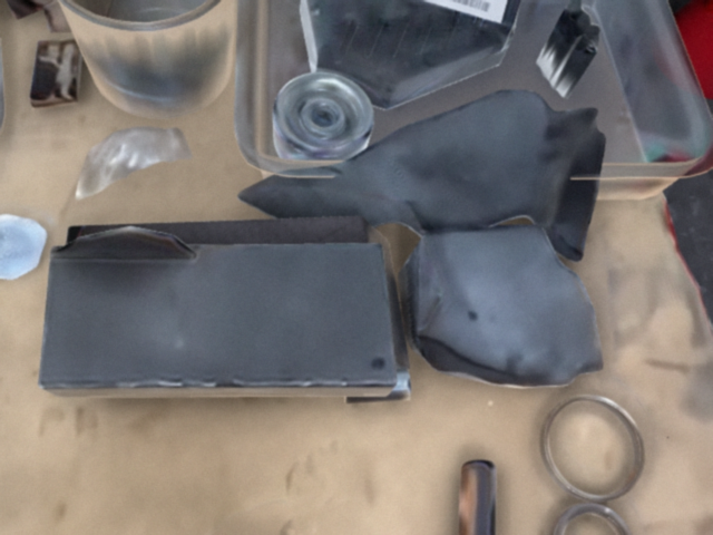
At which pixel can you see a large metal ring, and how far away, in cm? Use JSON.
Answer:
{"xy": [556, 474], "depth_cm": 31.3}

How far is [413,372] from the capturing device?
1.083 ft

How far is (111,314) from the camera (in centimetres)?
27.2

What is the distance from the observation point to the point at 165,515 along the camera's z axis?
29.4cm

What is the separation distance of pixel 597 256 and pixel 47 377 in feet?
0.841

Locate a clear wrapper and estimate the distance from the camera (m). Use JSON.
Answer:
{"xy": [135, 155], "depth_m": 0.324}

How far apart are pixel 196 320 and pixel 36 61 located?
0.172 meters

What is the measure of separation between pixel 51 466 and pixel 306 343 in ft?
0.389

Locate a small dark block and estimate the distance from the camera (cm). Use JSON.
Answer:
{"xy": [51, 56], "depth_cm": 35.6}

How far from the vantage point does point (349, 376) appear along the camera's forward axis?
0.268 metres

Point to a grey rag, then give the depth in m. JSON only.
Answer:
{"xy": [514, 144], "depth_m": 0.294}

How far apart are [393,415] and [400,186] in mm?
99

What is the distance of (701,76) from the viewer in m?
1.267

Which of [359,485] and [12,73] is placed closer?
[359,485]

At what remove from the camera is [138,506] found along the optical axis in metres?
0.294

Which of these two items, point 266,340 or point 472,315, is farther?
point 472,315

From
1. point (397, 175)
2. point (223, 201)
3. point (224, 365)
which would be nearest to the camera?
point (224, 365)

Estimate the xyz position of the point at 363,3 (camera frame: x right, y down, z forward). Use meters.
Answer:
(0.004, -0.131, 0.365)

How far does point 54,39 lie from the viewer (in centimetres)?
36.0

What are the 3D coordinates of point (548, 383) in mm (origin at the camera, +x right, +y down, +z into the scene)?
(86, 52, 331)

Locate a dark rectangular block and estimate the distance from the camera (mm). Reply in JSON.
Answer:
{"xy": [206, 301], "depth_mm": 276}

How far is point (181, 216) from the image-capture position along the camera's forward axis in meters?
0.344
